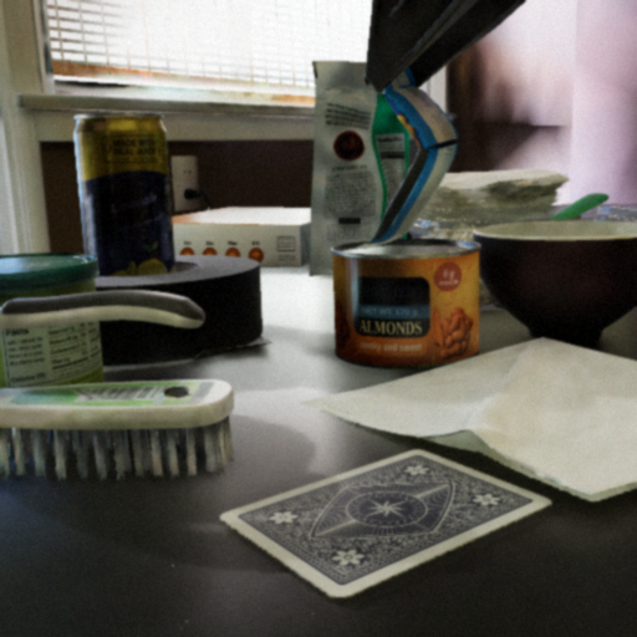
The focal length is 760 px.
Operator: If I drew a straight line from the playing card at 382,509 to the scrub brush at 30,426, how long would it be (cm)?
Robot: Approximately 12.9 cm
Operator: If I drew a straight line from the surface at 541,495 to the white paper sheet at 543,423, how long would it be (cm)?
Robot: Approximately 5.4 cm
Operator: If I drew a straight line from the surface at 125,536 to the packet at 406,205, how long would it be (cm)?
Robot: Approximately 25.1 cm
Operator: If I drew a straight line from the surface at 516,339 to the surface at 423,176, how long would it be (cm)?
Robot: Approximately 12.8 cm
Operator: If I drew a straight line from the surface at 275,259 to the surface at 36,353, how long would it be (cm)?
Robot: Approximately 51.9 cm
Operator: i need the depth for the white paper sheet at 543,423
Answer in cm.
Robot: Approximately 30.1 cm
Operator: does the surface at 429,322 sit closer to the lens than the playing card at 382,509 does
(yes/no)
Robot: No
